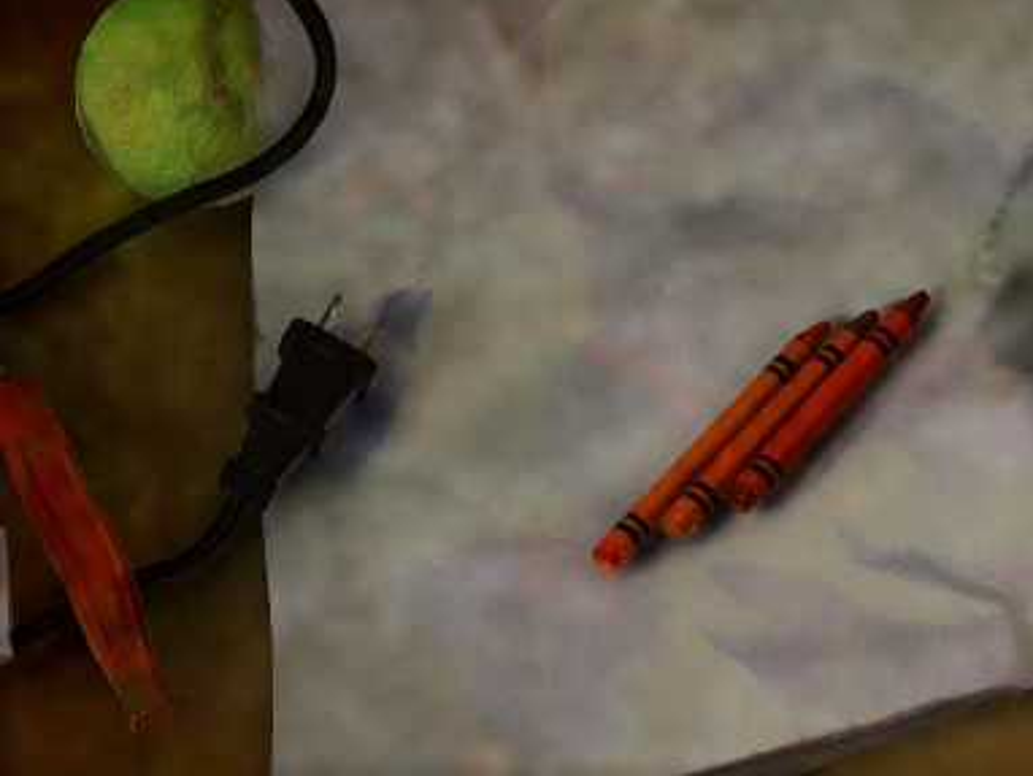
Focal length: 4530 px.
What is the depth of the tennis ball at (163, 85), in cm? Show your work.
Physical size ≈ 5.1 cm
Opposite edges: (76, 100), (261, 70)
Apparent size = √((261 - 76)² + (100 - 70)²) = 187 px
Depth = focal length × physical size / apparent size = 4530 × 5.1 / 187 = 123.5 cm
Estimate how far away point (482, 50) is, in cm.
118.4
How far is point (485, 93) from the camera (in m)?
1.185
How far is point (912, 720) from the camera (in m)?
1.062
